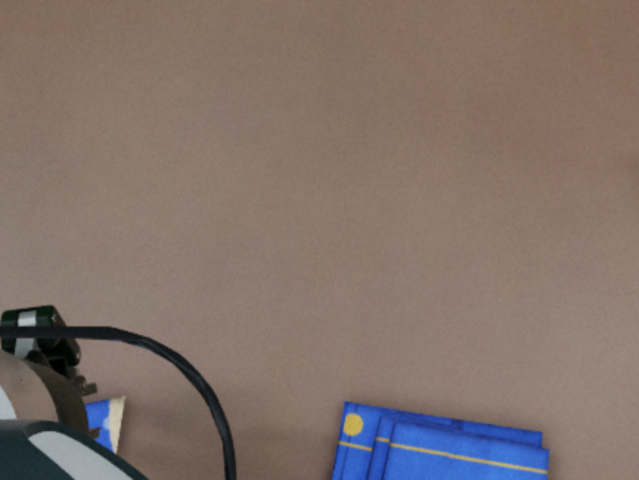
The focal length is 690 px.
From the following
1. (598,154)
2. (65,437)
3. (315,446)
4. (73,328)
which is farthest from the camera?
(598,154)

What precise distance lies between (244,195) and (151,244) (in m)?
0.083

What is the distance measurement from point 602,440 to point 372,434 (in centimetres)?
18.7

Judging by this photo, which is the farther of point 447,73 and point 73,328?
point 447,73

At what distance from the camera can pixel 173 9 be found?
62.7 cm

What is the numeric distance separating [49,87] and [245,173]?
180mm

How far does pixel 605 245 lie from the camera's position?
22.98 inches

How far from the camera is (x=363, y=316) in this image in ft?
1.847

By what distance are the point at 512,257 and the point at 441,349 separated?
3.95 inches

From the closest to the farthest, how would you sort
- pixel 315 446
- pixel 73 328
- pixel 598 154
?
pixel 73 328, pixel 315 446, pixel 598 154

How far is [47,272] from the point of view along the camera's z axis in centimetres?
56.6

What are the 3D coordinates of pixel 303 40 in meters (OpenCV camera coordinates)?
(-0.014, -0.181, 0.624)

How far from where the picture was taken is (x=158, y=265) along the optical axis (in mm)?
569

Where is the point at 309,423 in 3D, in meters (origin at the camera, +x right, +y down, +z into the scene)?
(-0.007, 0.140, 0.542)

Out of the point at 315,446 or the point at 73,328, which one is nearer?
the point at 73,328

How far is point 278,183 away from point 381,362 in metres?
0.171

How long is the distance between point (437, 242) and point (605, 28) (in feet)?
0.914

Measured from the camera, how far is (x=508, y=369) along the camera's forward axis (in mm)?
555

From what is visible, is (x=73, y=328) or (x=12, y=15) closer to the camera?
(x=73, y=328)

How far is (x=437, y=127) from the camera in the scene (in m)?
0.607

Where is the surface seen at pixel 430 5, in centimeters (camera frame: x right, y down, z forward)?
(10.5, -22.2, 63.8)

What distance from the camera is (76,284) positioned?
56.4cm

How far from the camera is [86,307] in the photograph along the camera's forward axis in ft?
1.836
